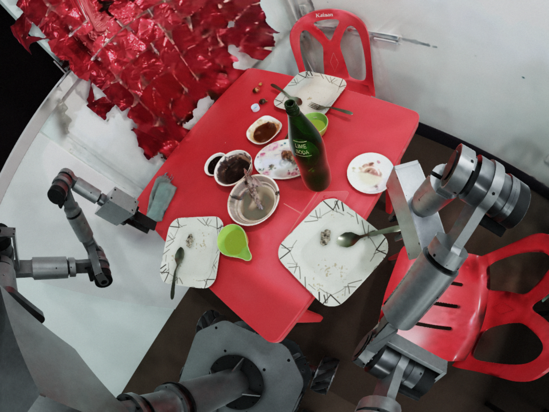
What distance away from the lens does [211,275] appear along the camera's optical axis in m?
0.659

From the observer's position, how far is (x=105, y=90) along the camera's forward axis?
2.112 feet

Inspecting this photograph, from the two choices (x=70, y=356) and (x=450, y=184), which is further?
(x=70, y=356)

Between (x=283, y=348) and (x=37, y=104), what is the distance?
2.396 m

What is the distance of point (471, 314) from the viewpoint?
635mm

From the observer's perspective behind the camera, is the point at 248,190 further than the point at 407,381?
Yes

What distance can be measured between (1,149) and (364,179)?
8.207 feet

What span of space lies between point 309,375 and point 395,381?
84.0 cm

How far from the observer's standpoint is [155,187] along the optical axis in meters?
0.898

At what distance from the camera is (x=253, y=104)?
88.7 centimetres

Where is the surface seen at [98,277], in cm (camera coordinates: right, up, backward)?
(-50.6, -20.6, -59.2)

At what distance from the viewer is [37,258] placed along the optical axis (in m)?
0.488

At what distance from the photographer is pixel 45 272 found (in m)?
0.490

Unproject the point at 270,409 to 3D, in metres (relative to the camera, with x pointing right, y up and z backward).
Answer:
(-0.016, -0.796, -0.780)

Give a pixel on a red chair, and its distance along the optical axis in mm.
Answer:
(338, 65), 1152 mm

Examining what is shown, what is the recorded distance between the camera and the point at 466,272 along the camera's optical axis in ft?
2.271

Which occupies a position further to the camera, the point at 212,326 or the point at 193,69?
the point at 212,326

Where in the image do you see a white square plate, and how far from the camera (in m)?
(306, 258), 0.605 m

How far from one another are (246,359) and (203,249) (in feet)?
1.727
